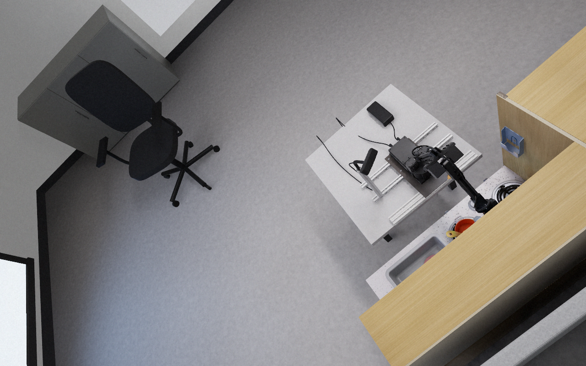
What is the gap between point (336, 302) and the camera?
2104 mm

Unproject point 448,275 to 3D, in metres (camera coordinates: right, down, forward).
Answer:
(0.383, 0.228, 0.894)

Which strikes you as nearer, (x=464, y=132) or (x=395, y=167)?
(x=395, y=167)

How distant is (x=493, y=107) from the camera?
2.101 m

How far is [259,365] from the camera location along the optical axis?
7.167 ft

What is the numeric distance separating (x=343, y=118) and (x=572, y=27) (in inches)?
55.37

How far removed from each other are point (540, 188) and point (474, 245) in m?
0.205

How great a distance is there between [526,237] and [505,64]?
67.95 inches

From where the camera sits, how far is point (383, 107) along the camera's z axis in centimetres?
163.1

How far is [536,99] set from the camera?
958mm

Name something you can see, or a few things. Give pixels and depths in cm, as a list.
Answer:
- black box (379,110): 163.5 cm

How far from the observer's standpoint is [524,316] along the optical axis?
1.445 metres

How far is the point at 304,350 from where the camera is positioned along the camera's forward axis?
208.4cm

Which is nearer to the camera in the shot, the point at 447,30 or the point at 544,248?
the point at 544,248

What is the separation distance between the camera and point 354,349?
1951mm

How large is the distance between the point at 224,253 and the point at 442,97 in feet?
6.018

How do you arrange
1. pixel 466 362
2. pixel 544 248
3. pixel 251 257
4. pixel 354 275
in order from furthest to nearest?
pixel 251 257, pixel 354 275, pixel 466 362, pixel 544 248

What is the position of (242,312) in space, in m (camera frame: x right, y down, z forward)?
(-0.331, 0.853, 2.395)
